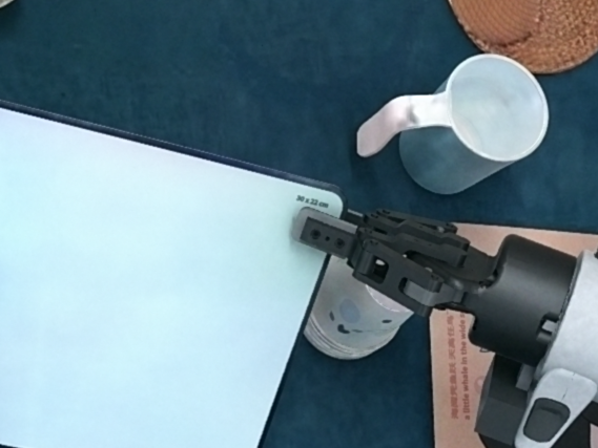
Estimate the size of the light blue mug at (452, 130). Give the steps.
Real span ≈ 11.6 cm
Endpoints: (401, 159), (538, 84)
Apparent span = √((538 - 401)² + (159 - 84)²) = 156 px
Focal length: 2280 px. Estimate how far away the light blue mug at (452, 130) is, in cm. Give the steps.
Depth = focal length × real span / apparent span = 2280 × 11.6 / 156 = 169.5 cm
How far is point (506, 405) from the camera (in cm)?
140.9
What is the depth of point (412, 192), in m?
1.634
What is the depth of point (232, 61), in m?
1.605
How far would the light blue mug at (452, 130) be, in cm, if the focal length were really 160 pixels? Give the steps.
Depth = focal length × real span / apparent span = 160 × 11.6 / 156 = 11.9 cm
